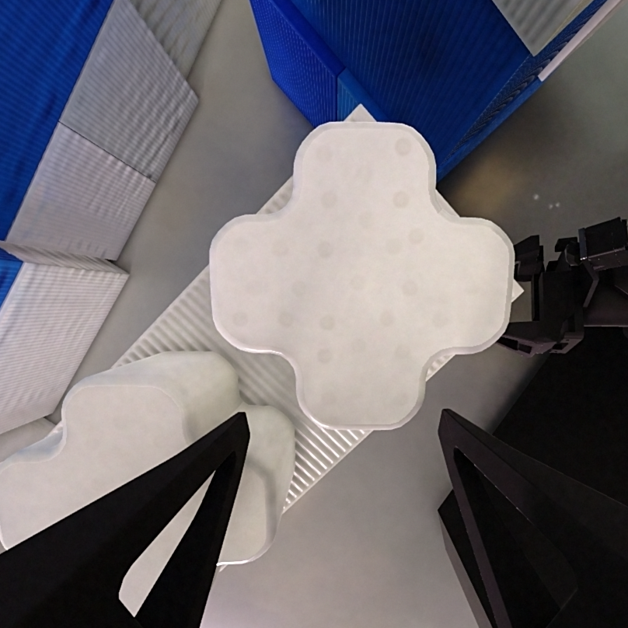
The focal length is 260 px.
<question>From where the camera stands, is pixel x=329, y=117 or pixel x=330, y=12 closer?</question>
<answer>pixel x=330, y=12</answer>
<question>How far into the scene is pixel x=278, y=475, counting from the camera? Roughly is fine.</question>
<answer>13 centimetres</answer>
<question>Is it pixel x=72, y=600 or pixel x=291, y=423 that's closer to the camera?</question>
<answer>pixel x=72, y=600</answer>
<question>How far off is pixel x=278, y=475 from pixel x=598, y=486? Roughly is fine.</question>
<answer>38 centimetres</answer>
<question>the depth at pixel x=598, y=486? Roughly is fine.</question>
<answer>24 centimetres</answer>
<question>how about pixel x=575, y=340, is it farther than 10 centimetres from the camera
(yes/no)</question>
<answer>yes</answer>
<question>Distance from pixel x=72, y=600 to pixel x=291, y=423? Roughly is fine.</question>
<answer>13 centimetres</answer>
